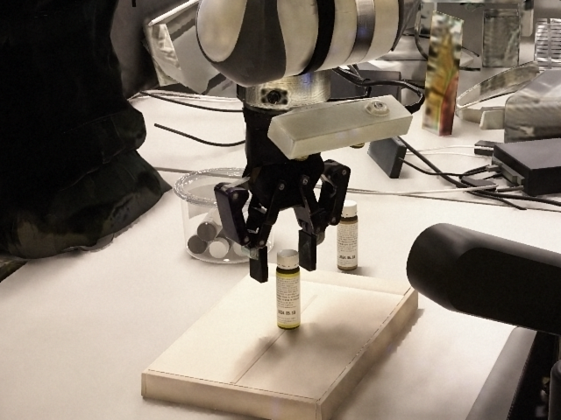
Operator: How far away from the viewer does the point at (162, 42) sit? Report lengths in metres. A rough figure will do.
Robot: I'd say 2.4m.
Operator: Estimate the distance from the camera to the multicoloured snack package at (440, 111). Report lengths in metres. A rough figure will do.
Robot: The depth is 2.1m.
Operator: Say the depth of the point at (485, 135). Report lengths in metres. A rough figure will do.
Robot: Roughly 2.1m.
